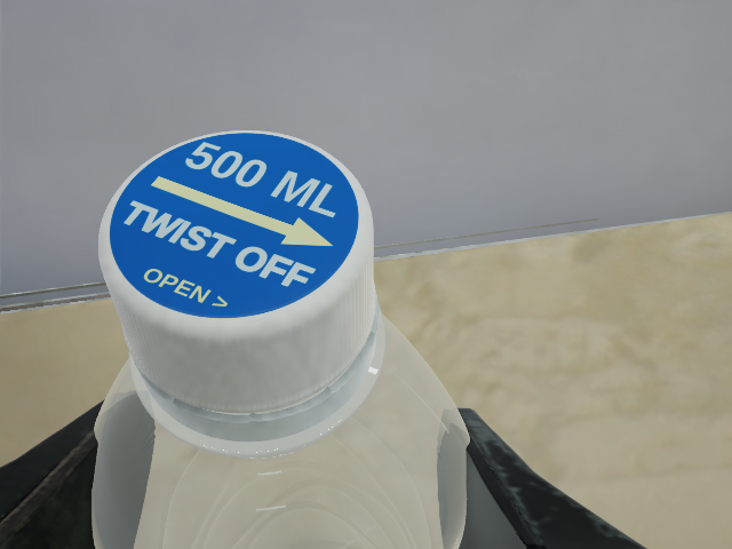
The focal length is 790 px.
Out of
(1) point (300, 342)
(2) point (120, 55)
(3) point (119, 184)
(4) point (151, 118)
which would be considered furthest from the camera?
(3) point (119, 184)

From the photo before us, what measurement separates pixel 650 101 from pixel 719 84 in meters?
0.03

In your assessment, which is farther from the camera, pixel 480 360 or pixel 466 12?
pixel 480 360

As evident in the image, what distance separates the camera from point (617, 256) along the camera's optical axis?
1.170ft

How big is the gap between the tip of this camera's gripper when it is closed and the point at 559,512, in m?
0.06

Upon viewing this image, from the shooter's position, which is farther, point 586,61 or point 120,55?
point 586,61

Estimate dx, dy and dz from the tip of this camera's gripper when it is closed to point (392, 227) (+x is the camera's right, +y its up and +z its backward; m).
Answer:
(0.026, 0.042, -0.226)

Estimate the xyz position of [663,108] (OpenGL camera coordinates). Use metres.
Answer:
(0.127, 0.071, -0.339)

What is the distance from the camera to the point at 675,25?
305mm

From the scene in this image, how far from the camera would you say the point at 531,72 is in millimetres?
309

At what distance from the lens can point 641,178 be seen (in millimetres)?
375

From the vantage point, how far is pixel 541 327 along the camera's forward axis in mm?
332

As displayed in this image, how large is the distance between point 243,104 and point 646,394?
192 mm

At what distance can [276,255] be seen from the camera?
81 mm

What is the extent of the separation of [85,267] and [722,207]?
312 millimetres

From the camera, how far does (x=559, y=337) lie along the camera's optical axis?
32.9 centimetres

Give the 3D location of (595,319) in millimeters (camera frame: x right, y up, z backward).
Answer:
(97, -19, -335)

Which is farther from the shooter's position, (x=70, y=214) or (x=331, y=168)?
(x=70, y=214)

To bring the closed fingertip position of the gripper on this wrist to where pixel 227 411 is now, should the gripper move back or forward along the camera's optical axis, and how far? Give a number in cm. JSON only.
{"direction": "back", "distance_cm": 5.4}

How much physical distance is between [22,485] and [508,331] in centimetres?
25.3

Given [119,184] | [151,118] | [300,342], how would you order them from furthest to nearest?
[119,184] > [151,118] > [300,342]

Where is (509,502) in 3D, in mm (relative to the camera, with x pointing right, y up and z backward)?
(18, -28, -99)

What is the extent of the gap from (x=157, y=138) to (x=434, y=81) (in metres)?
0.11

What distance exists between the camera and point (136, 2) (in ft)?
0.83

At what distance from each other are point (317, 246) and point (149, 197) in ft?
0.06

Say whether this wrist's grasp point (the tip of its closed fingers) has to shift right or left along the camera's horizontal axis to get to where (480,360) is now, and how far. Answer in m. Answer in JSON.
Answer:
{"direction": "right", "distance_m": 0.060}

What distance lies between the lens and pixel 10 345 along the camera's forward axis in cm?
31.6
